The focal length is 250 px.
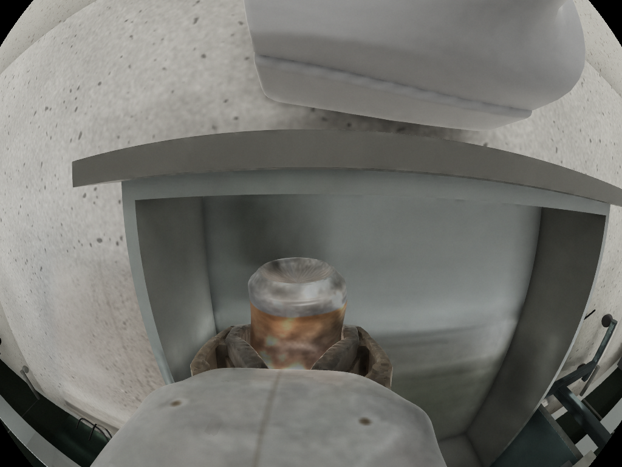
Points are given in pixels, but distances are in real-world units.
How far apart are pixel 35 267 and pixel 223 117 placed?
823 millimetres

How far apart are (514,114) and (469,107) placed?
3.15 inches

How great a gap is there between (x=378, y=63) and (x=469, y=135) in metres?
0.32

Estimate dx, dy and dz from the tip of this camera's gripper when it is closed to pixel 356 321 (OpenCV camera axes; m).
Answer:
(0.067, 0.035, 0.116)

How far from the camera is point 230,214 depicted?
0.26 metres

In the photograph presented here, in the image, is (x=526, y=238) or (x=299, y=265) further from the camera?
(x=526, y=238)

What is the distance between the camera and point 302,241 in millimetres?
269

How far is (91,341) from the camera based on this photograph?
0.51 metres

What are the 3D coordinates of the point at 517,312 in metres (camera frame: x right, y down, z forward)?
(0.338, 0.130, 0.297)

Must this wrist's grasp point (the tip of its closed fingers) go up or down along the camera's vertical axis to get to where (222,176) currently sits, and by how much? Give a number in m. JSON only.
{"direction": "up", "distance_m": 0.108}

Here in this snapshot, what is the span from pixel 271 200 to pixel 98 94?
0.53 metres

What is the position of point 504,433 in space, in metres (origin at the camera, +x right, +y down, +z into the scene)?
(0.359, 0.371, 0.254)

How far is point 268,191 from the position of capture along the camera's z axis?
0.458 feet

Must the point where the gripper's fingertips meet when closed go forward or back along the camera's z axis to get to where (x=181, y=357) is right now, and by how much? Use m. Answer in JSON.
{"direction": "forward", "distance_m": 0.022}

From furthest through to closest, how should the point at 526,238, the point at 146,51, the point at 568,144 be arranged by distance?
the point at 568,144
the point at 146,51
the point at 526,238

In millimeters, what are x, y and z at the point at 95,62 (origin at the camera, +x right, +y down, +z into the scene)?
(-513, -406, 335)

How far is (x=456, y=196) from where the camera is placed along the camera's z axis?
5.50 inches

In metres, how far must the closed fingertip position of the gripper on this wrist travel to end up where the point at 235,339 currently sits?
0.06

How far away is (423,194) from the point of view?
140mm

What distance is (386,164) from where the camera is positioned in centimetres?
11.7

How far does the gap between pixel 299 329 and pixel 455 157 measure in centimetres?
12.8

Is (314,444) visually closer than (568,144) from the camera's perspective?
Yes

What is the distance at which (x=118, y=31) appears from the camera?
1.047ft

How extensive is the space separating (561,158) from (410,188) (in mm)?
647

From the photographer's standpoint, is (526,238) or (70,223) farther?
(70,223)

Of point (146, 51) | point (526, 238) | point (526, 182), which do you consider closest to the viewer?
point (526, 182)

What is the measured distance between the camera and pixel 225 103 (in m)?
0.38
